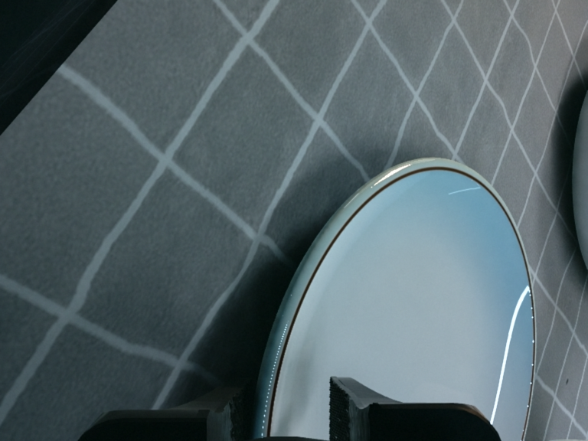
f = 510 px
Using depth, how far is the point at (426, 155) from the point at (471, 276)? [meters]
0.06 meters.
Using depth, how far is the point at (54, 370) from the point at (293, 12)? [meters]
0.13 meters.
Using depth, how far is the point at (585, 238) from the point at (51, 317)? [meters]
0.31 meters.
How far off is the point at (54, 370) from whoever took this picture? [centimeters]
12 centimeters.
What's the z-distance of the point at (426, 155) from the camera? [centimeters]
23 centimeters.
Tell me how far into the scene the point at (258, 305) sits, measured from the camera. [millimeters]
165 millimeters.
